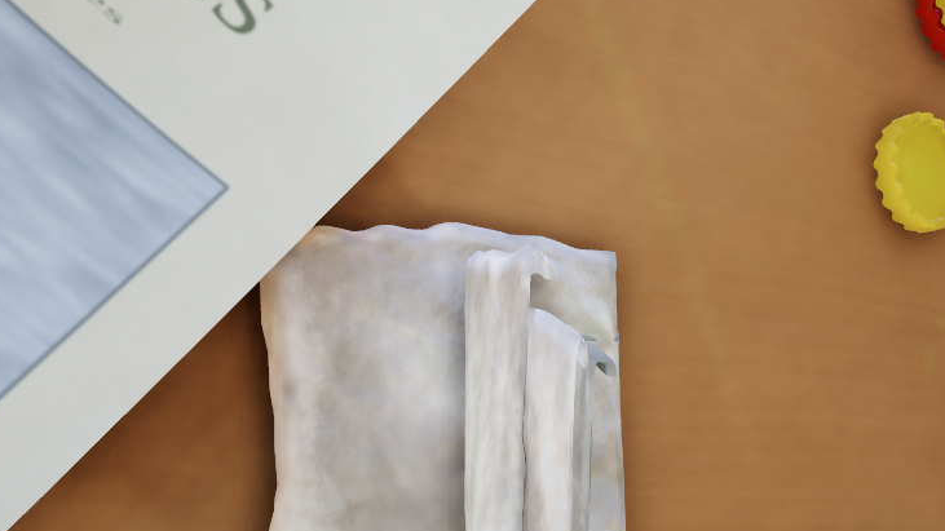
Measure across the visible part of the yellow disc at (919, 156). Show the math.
Actual size: about 3.2 cm
Edge pixels: (916, 112), (925, 232)
Size in pixels = sqrt((925 - 916)^2 + (232 - 112)^2) = 120 px
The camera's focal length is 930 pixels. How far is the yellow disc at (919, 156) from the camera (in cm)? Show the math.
Depth = focal length * actual size / size in pixels = 930 * 3.2 / 120 = 24.8 cm
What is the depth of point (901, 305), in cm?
25.1
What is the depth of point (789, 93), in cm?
23.5
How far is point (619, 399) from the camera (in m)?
0.196
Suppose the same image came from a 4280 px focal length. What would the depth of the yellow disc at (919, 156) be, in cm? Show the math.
Depth = focal length * actual size / size in pixels = 4280 * 3.2 / 120 = 114.1 cm
